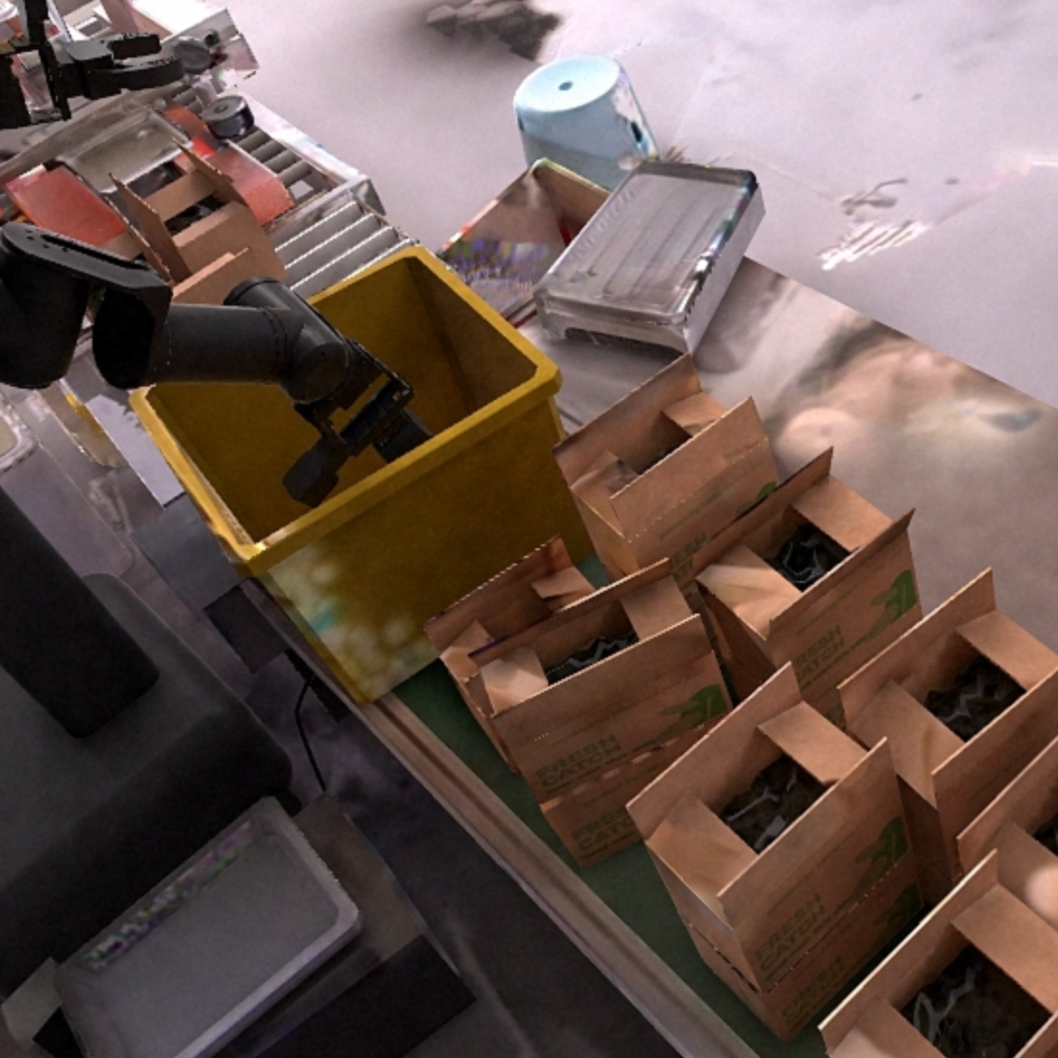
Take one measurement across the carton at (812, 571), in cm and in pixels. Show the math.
Real size: about 21.0 cm
Endpoints: (723, 644), (884, 513)
Size in pixels = sqrt((884 - 723)^2 + (644 - 513)^2) = 208 px
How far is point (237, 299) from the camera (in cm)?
136.7
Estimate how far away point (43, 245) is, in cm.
114.0
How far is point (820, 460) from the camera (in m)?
1.315
